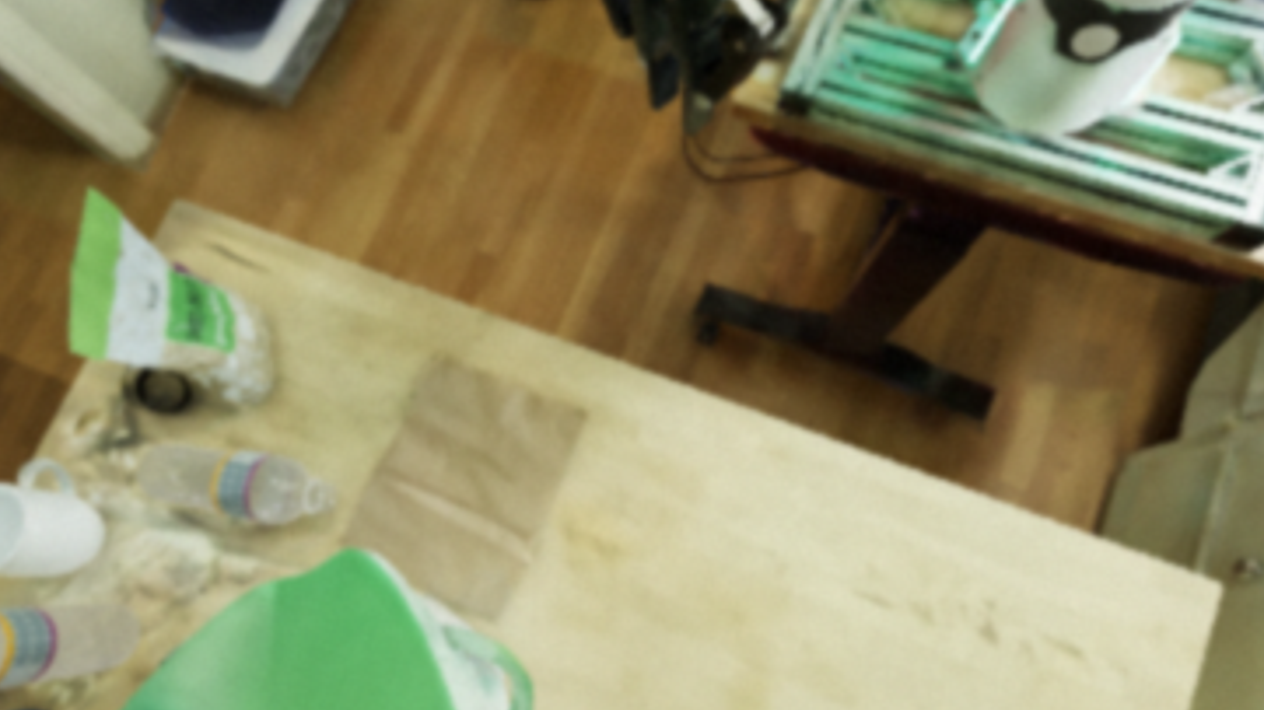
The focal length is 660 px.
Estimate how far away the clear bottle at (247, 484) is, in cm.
60.7
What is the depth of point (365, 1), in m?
1.911
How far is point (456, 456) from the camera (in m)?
0.625
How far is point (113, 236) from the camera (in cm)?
50.4
